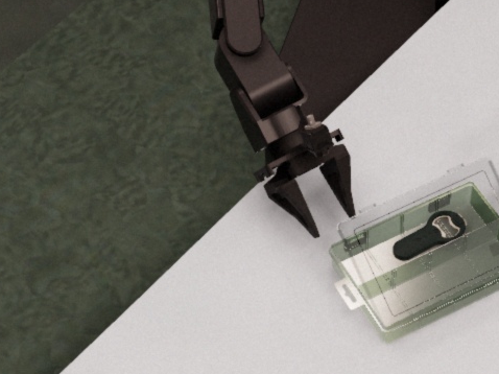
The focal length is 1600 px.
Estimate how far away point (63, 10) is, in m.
3.013
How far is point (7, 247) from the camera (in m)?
2.693
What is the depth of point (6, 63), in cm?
294.2
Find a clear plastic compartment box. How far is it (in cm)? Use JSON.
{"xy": [397, 286], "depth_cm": 177.4}
